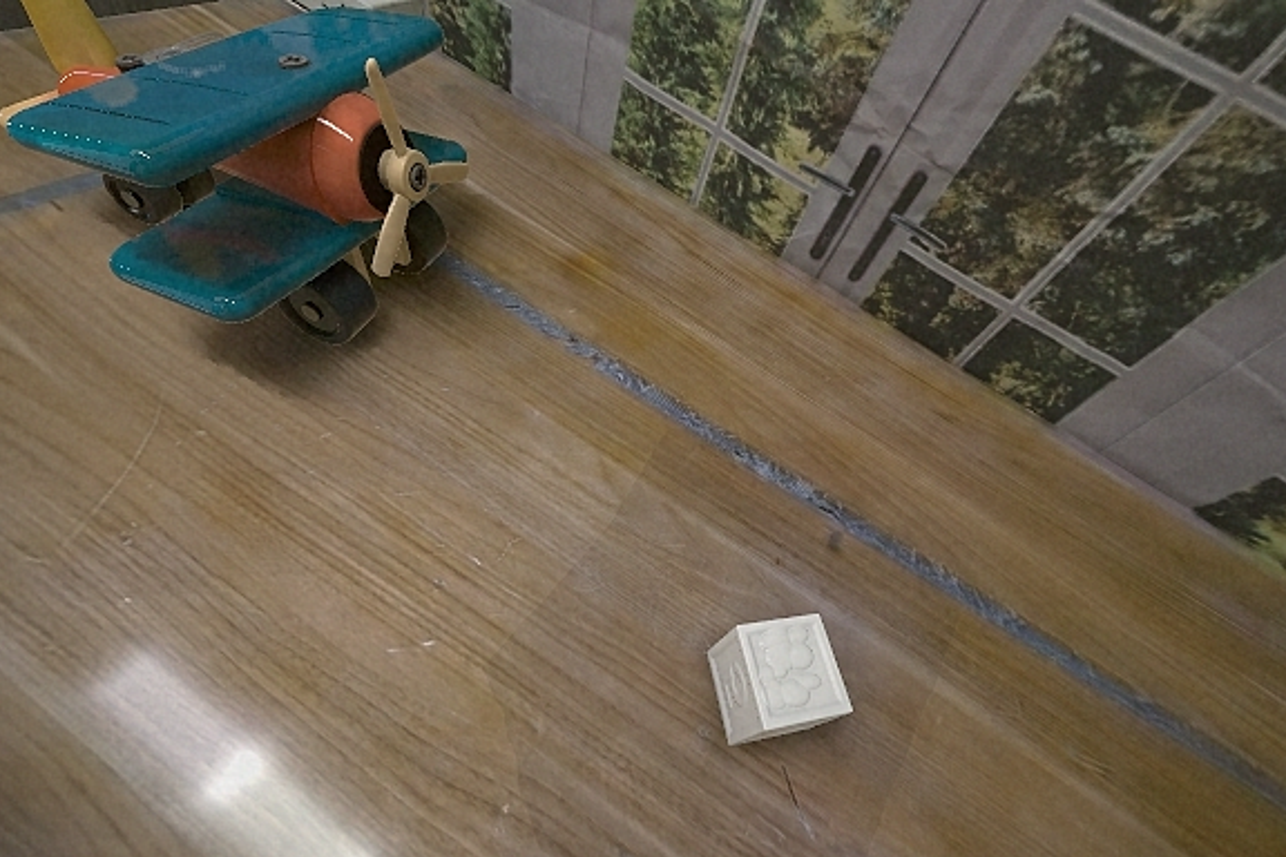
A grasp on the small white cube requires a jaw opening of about 7.3 cm.
